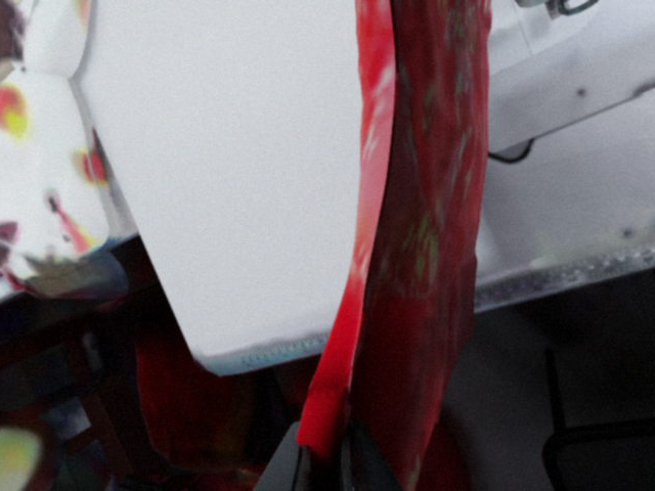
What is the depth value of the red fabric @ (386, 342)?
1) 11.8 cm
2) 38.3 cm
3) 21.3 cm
1
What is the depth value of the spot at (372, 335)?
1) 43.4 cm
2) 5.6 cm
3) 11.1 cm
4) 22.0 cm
3
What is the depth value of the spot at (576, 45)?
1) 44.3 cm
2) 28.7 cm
2
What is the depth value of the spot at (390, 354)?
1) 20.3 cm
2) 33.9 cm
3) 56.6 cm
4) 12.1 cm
4
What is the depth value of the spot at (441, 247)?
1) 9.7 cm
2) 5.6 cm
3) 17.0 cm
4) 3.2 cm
3
